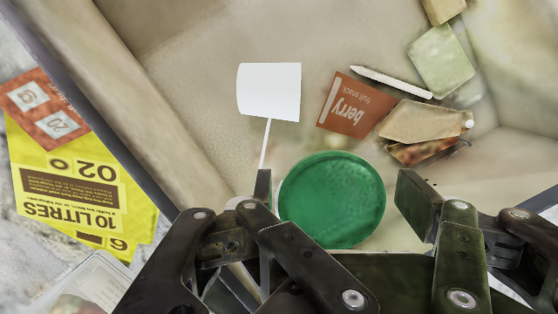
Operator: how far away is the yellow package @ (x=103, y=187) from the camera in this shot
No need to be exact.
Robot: It's 31 cm away.
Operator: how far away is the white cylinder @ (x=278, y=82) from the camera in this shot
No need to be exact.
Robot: It's 23 cm away.
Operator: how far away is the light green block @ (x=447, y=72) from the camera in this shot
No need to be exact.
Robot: It's 27 cm away.
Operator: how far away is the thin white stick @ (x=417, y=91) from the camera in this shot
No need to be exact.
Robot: It's 27 cm away.
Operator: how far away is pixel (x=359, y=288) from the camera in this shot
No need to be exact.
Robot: It's 7 cm away.
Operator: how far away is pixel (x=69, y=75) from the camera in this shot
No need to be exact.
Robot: It's 18 cm away.
